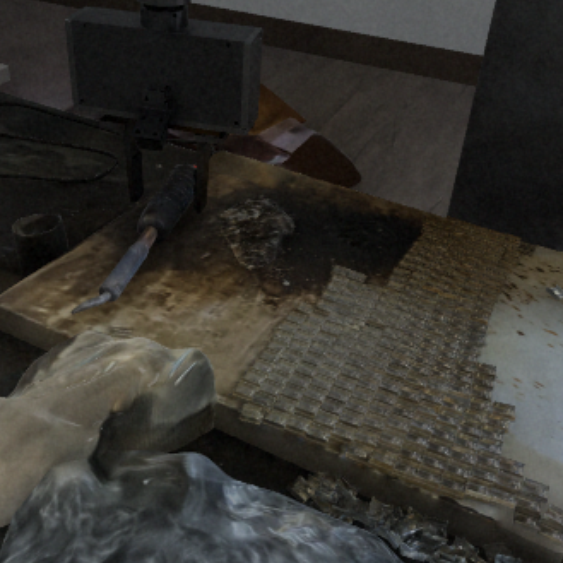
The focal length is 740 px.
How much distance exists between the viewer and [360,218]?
78.0 centimetres

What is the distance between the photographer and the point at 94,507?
0.451 meters

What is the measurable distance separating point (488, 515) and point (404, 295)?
0.232 m

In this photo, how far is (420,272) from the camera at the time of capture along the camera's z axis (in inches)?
27.37

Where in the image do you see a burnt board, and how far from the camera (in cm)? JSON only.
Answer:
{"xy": [238, 276], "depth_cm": 67.6}

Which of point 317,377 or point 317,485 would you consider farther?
point 317,377

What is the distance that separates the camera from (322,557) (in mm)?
441

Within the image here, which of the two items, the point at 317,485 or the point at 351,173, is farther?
the point at 351,173

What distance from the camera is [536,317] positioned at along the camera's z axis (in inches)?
25.93

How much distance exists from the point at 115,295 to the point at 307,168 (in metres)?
1.890

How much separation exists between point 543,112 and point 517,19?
10.7cm

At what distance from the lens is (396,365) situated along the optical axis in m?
0.585

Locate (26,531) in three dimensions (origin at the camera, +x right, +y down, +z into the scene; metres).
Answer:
(-0.158, 0.154, 0.456)

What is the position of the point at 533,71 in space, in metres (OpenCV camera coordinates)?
(0.277, -0.232, 0.821)

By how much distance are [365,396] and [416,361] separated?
61 millimetres

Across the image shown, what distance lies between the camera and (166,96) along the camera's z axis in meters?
0.633

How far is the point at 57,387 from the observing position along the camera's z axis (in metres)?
0.512

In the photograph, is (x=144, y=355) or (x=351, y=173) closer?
(x=144, y=355)
